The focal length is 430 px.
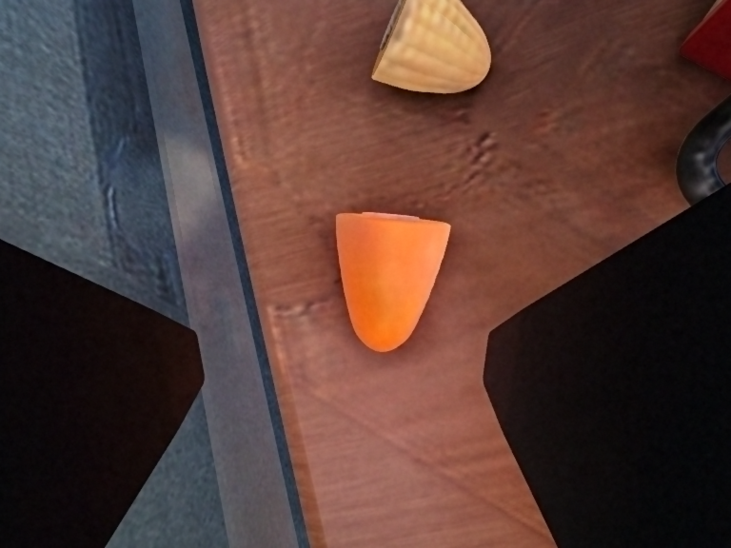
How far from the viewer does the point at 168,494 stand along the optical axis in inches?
7.31

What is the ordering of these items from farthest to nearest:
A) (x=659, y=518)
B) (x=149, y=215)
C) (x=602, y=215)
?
(x=149, y=215), (x=602, y=215), (x=659, y=518)

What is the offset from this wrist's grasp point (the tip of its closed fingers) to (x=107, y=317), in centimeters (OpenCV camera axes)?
(-2.8, -1.0, -3.0)

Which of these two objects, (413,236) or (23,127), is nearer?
(413,236)

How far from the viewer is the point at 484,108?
0.15 m

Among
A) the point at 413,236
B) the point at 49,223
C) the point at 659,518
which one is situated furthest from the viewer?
the point at 49,223

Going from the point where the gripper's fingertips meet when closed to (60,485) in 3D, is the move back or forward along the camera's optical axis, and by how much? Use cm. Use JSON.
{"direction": "back", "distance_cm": 3.7}

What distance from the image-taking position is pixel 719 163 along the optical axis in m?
0.14

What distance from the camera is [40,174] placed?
7.00 inches

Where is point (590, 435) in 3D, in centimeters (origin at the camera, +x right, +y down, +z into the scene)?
(2.5, 1.8, 4.7)

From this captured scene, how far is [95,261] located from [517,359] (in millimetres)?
187

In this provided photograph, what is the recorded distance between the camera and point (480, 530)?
14.3cm

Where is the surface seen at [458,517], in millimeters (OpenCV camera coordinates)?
(31, 81, 144)

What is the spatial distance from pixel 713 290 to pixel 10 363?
60 millimetres

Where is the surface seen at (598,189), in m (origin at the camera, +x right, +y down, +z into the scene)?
(0.079, -0.029, 0.147)

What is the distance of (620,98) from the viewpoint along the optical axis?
0.488 ft

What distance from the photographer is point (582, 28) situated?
6.00 inches

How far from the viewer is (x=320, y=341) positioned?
0.16 metres

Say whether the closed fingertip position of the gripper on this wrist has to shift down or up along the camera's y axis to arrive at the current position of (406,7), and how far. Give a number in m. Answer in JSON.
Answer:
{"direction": "up", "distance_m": 0.093}

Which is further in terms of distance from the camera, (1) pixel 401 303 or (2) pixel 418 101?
(2) pixel 418 101

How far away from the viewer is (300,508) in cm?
26.0

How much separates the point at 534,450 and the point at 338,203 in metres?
0.12

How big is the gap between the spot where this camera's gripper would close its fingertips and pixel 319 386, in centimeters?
7.6

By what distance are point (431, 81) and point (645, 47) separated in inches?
3.05

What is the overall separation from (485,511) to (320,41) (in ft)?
0.59

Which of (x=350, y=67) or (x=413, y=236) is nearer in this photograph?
(x=413, y=236)

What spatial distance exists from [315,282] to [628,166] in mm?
115
